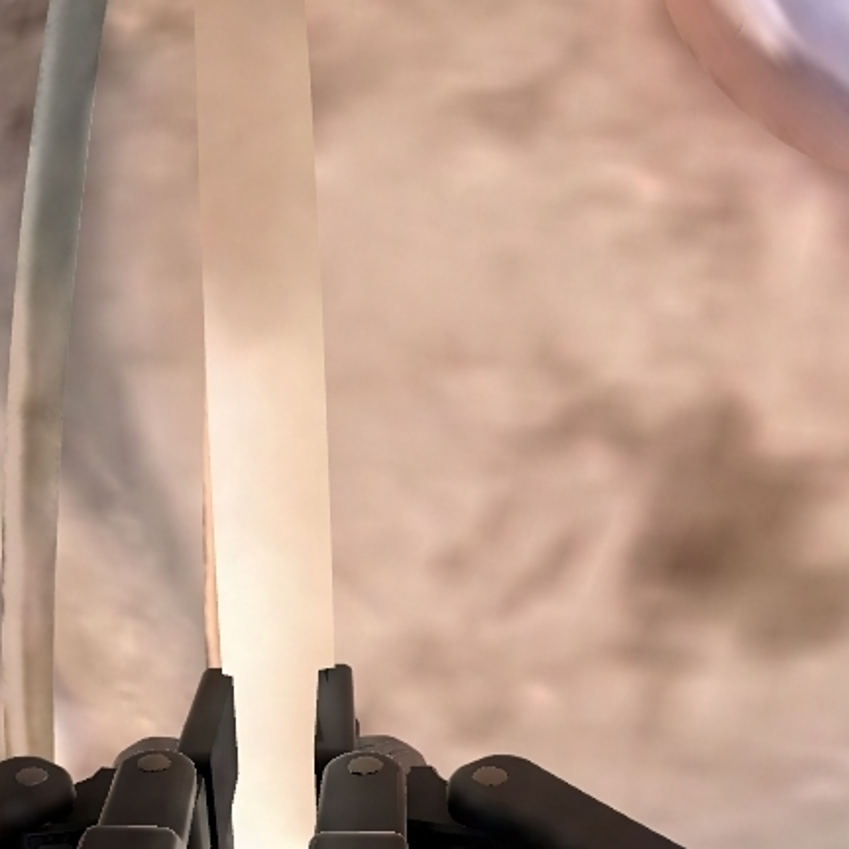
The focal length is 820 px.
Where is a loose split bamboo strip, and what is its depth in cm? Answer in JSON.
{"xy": [246, 93], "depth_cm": 14.9}
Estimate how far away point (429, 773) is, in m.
0.118
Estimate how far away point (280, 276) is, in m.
0.150
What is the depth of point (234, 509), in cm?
15.1
